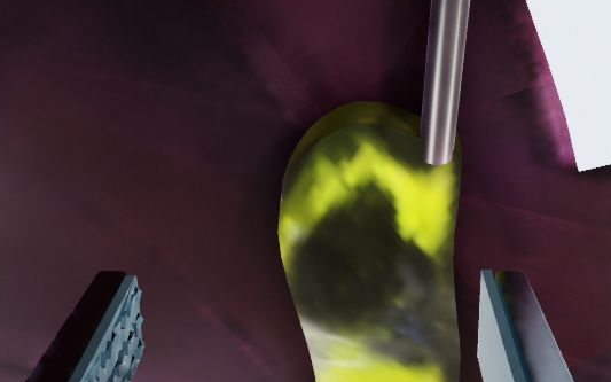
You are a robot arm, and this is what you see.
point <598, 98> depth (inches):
8.6
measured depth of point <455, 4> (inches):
7.7
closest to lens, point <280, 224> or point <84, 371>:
point <84, 371>
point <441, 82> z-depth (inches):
8.1
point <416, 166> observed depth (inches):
8.7
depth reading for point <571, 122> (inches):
8.7
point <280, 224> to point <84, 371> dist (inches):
2.9
